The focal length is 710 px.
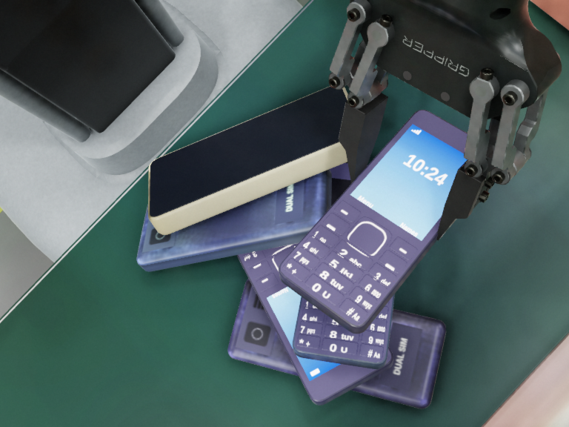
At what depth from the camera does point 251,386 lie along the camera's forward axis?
0.465 meters

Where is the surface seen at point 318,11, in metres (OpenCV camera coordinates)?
(0.024, -0.147, 0.518)

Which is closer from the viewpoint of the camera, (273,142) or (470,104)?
(470,104)

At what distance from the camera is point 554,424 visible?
1.359 feet

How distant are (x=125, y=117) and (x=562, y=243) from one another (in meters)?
0.686

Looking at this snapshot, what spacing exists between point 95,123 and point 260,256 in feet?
1.868

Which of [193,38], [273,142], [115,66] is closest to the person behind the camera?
[273,142]

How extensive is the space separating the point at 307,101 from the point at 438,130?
111mm

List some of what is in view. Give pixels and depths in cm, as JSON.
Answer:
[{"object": "purple-blue phone", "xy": [411, 202], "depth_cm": 38.1}]

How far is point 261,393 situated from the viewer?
46.2 cm

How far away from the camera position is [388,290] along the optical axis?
1.171 ft

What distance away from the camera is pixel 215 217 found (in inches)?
18.23

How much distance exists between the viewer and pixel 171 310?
0.489 m

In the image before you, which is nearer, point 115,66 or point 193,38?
point 115,66

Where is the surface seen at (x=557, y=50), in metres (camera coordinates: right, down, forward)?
(0.183, -0.109, 0.472)

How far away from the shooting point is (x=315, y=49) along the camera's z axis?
51.1 centimetres

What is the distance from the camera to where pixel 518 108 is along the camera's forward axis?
0.935ft

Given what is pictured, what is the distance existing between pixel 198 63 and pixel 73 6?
0.839 feet
